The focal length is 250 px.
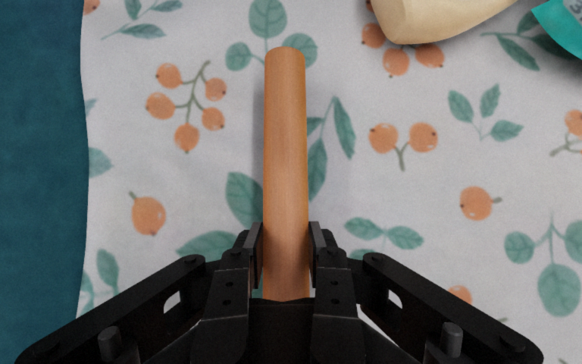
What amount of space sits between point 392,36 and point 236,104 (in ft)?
0.409

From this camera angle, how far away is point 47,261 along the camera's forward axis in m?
0.182

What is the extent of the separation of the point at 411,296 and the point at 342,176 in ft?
0.364

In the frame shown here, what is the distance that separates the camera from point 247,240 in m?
0.128

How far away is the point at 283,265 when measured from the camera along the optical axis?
5.41 inches

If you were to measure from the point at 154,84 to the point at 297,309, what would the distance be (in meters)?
0.190

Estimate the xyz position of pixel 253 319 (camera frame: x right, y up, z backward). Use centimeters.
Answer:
(-1.1, -4.1, -7.6)

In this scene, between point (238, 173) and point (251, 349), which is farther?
point (238, 173)

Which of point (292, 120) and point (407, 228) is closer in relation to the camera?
point (292, 120)

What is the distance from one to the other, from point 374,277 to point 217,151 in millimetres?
138

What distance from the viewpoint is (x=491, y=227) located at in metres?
0.185

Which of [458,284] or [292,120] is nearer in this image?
[292,120]

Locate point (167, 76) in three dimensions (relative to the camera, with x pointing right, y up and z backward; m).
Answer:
(-0.093, 0.080, -0.193)

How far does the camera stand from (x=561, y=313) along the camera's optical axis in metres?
0.179

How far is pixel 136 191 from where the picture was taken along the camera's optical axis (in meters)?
0.185

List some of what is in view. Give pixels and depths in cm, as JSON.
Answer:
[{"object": "wooden rod", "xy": [280, 75], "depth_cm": 15.2}]

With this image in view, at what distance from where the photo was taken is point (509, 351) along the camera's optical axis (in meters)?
0.063

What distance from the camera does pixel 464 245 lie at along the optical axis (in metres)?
0.184
